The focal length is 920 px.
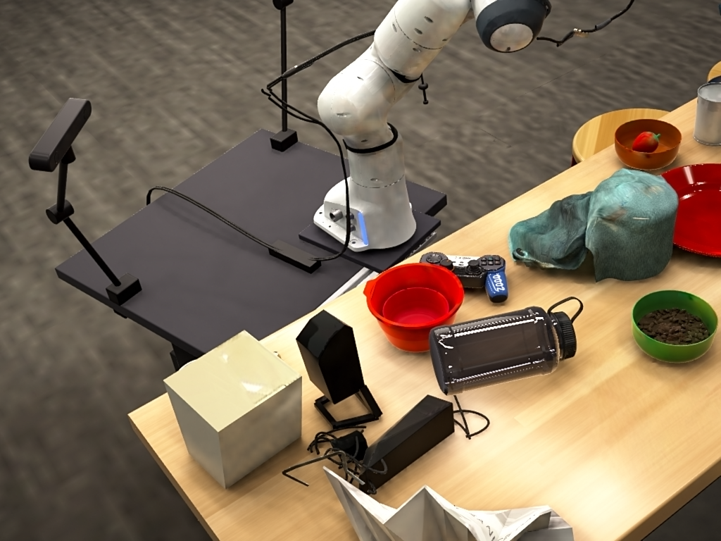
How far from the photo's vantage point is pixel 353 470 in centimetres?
121.1

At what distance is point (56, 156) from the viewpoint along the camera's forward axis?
138.9cm

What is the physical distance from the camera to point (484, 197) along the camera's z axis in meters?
3.299

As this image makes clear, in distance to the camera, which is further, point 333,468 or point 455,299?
point 455,299

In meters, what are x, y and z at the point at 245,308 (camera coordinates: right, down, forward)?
(-0.229, 0.075, 1.836)

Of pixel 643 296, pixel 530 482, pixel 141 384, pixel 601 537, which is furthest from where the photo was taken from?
pixel 141 384

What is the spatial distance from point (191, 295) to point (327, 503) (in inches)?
30.84

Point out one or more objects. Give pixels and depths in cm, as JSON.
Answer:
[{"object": "teal towel", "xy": [641, 198], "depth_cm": 141.4}, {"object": "black speaker", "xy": [332, 365], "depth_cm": 123.5}, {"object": "white box", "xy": [227, 429], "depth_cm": 113.4}, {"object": "dark container", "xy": [452, 348], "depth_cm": 126.9}]

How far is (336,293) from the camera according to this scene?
6.039ft

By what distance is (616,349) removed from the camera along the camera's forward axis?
1.363 m

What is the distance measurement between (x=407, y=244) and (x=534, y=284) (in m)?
0.467

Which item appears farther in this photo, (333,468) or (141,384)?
(141,384)

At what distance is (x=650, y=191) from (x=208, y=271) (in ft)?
3.065

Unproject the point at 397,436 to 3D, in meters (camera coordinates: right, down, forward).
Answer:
(0.048, 0.217, 1.207)

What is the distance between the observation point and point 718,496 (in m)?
2.253

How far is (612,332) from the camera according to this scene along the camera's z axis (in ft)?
4.564

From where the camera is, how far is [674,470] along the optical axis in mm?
1189

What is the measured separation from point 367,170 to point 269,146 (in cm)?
57.5
